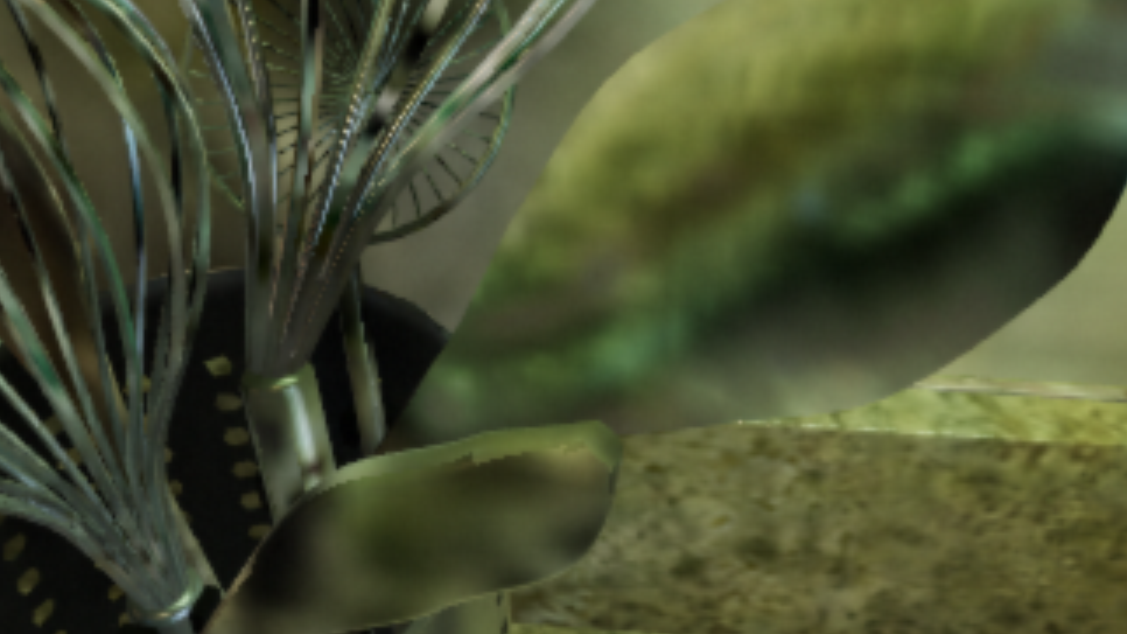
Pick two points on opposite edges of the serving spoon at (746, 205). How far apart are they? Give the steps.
Physical size: about 5.4 cm
Edge pixels: (685, 21), (815, 412)
Apparent size = sqrt((815 - 685)^2 + (412 - 21)^2) = 412 px
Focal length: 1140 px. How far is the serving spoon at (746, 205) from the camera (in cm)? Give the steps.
Distance = focal length * physical size / apparent size = 1140 * 5.4 / 412 = 14.9 cm
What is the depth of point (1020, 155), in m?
0.14
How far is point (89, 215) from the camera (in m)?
0.14
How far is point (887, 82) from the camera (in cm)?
13.8
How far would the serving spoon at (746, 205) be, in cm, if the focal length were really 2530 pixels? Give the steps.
Distance = focal length * physical size / apparent size = 2530 * 5.4 / 412 = 33.2 cm
